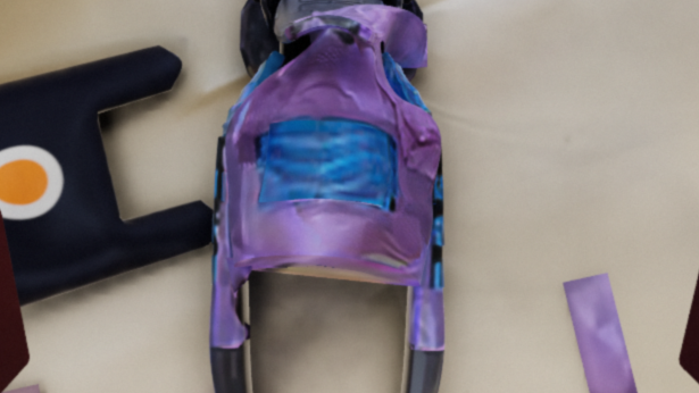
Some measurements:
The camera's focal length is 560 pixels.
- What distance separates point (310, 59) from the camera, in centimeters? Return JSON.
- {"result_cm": 13}
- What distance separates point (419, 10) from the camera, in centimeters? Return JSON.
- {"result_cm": 18}
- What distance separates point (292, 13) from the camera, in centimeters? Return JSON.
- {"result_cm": 16}
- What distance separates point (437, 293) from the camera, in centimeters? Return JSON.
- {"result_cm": 15}
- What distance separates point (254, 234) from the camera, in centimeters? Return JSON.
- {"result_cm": 14}
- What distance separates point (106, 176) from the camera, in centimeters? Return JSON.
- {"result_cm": 17}
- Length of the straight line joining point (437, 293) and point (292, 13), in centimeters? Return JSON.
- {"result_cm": 9}
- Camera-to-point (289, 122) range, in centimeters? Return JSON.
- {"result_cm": 14}
